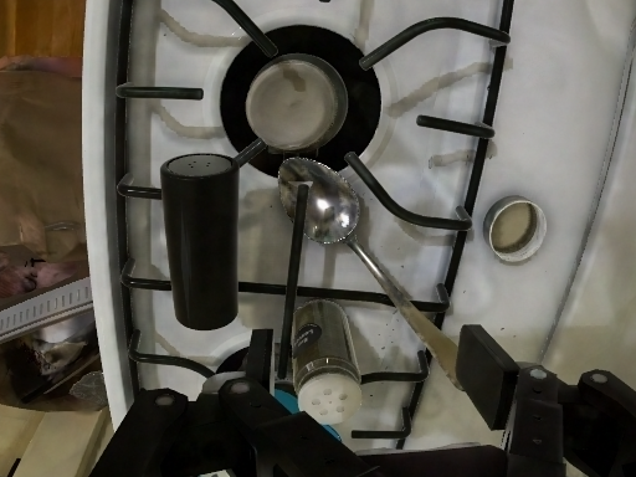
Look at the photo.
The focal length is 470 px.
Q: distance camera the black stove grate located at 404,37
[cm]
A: That's 23.3 cm.
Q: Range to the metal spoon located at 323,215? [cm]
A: That's 31.1 cm.
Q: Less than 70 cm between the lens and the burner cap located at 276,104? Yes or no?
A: yes
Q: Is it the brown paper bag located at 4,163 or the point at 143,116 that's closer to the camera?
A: It looks like the point at 143,116 is nearer.
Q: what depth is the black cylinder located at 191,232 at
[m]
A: About 0.226 m.
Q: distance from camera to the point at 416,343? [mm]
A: About 352 mm from the camera.
